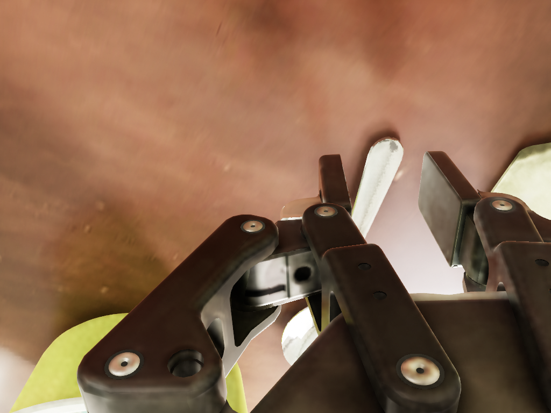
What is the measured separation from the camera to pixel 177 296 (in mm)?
99

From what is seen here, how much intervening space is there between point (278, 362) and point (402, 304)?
0.646 feet

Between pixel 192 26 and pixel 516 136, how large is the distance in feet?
0.395

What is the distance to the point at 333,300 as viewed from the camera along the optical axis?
10.4cm

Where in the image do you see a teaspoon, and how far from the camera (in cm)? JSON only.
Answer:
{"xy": [379, 163], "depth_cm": 18.5}

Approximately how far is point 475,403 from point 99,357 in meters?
0.061

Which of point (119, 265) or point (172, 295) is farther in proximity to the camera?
point (119, 265)

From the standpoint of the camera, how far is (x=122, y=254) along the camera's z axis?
213mm

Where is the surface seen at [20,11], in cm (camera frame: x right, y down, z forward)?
(-7.4, -5.7, 14.7)

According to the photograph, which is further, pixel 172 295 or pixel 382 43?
pixel 382 43

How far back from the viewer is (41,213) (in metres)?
0.197

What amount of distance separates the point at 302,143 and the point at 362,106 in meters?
0.025

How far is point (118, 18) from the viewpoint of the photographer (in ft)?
0.492

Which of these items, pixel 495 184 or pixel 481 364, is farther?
pixel 495 184

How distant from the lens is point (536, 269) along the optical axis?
9.4 centimetres

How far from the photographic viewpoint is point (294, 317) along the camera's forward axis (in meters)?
0.237

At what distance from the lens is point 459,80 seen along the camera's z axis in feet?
0.551

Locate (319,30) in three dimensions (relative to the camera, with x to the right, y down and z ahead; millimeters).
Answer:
(14, -54, 155)
